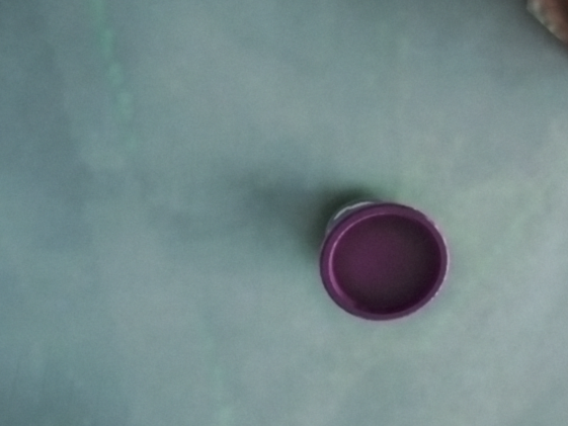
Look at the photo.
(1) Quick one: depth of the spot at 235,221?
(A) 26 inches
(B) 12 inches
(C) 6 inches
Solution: (B)
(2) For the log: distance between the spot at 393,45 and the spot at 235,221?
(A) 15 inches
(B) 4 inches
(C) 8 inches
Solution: (B)
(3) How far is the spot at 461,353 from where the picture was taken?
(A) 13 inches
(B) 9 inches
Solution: (A)
